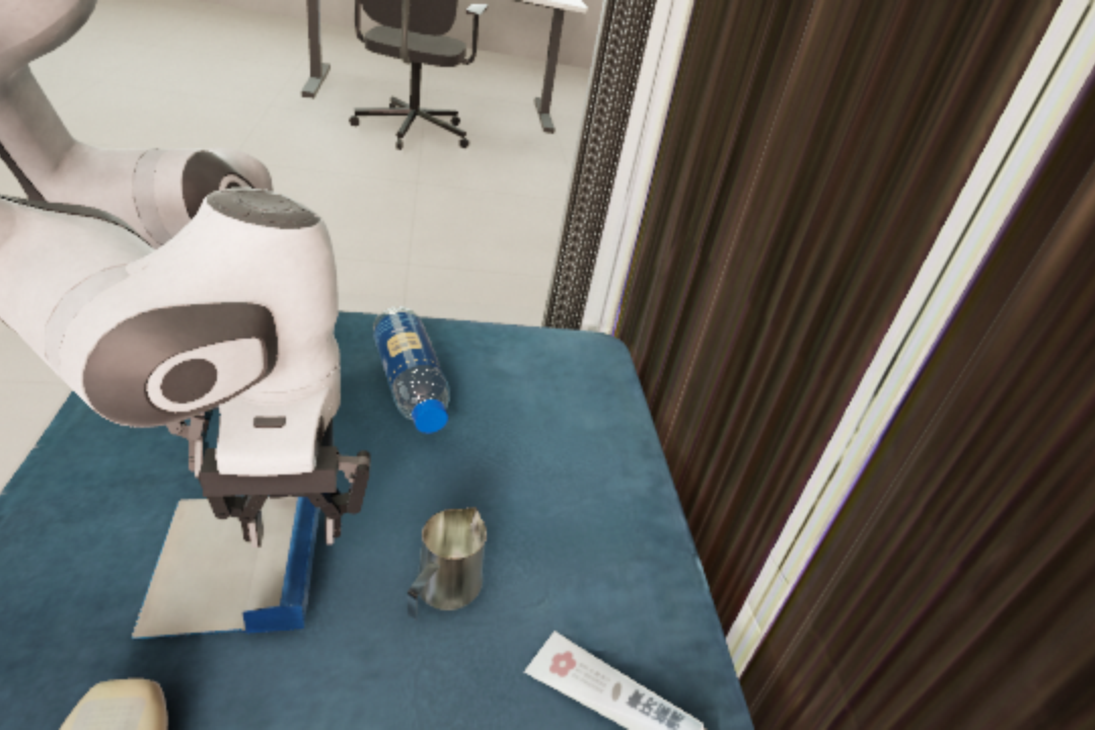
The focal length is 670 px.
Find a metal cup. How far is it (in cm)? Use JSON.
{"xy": [447, 546], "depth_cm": 69.8}
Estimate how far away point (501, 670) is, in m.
0.624
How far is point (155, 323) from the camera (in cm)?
39.0
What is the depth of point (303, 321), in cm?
47.2
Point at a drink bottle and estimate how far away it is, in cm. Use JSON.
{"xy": [408, 361], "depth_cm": 85.2}
